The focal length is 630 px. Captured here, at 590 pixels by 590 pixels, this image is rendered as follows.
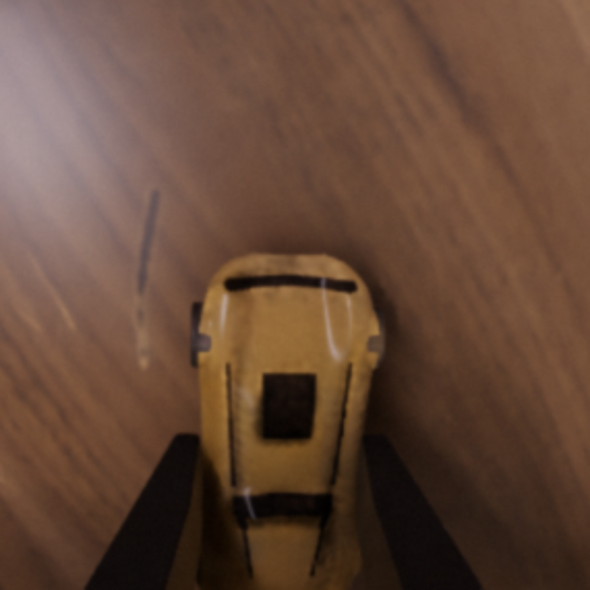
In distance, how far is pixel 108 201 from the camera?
0.125 meters

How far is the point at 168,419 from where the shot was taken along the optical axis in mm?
137

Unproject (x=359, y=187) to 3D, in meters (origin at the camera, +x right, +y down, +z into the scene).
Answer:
(0.014, -0.023, 0.132)

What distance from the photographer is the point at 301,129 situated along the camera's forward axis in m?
0.127

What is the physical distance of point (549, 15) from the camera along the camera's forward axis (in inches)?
5.11

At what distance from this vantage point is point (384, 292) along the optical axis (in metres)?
0.138

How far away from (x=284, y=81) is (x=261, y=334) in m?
0.056

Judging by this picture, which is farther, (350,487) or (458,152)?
(458,152)

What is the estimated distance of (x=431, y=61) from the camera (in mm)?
128

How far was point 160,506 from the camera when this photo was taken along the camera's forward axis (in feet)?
0.292

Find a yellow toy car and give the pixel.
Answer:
(278, 462)

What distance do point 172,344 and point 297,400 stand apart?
4.2 cm

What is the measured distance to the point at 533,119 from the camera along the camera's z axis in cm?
13.4

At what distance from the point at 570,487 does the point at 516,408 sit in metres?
0.034

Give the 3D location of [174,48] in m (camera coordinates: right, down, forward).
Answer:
(-0.024, -0.050, 0.120)

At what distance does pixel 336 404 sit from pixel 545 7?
0.103 metres

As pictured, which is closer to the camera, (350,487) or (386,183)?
(350,487)
